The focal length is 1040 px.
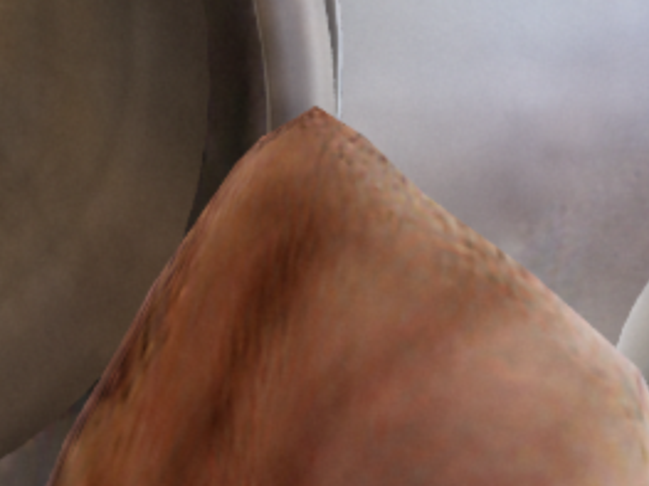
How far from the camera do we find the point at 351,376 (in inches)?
3.25

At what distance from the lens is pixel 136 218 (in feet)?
0.772

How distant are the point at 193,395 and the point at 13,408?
0.169 metres

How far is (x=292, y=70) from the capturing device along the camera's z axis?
16.3 cm

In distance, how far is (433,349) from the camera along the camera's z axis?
0.270 feet

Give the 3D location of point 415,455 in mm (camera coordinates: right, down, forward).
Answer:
(7, 16, 81)

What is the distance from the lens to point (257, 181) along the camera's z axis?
95 mm

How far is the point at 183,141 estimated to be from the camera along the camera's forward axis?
0.721 ft

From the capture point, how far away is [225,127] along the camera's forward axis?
0.185 m

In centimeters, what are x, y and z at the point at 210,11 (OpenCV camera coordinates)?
(-2.0, -4.0, 17.7)

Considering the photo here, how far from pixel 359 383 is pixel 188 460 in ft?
0.061

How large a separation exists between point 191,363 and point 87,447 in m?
0.018

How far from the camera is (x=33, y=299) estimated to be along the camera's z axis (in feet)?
0.834

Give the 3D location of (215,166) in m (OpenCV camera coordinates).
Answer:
(-0.020, -0.014, 0.190)

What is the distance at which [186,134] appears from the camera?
0.219 metres
